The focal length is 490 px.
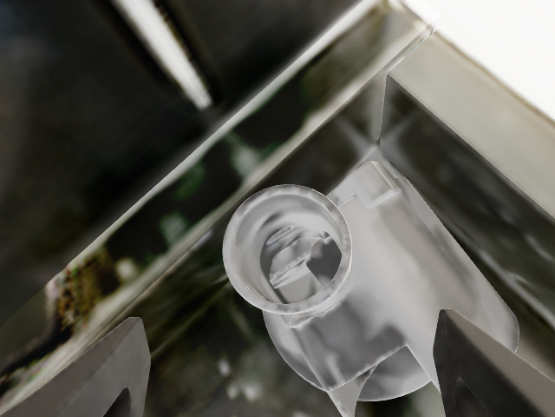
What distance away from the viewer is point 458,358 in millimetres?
96

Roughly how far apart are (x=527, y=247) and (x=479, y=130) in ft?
0.18

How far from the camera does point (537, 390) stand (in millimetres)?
72

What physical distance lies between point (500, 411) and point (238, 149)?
12.3cm

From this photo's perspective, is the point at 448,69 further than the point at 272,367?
No

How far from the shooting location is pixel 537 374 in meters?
0.08

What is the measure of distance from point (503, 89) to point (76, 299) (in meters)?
0.17

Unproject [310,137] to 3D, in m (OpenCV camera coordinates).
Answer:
(0.012, -0.025, 0.175)

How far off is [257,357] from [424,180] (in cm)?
11.9

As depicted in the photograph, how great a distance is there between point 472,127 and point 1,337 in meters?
0.18

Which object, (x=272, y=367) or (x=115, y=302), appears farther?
(x=272, y=367)

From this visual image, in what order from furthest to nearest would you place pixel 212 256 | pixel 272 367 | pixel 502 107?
pixel 272 367 → pixel 212 256 → pixel 502 107

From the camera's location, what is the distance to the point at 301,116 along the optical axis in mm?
175

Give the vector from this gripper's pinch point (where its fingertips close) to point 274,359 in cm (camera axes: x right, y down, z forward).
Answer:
(-0.5, 4.5, 12.8)

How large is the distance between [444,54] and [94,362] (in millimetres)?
152

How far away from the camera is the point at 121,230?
0.580 feet

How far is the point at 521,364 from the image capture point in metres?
0.08

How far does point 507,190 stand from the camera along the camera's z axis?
166mm

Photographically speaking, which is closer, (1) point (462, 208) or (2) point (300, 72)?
(2) point (300, 72)

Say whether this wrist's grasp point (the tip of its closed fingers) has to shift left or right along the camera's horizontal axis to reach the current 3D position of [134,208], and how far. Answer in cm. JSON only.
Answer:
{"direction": "left", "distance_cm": 5.5}

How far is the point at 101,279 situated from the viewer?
174 millimetres

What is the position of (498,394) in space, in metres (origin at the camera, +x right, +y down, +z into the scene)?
(0.036, 0.031, 0.079)

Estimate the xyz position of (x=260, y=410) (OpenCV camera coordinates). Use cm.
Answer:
(-0.8, 9.7, 23.5)

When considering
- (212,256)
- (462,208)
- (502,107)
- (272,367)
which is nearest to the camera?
(502,107)

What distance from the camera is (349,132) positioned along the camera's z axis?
20.3cm

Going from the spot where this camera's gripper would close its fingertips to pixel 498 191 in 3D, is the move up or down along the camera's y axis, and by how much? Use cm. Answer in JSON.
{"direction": "up", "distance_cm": 3.5}

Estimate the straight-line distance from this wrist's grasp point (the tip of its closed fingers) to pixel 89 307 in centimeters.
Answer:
9.2
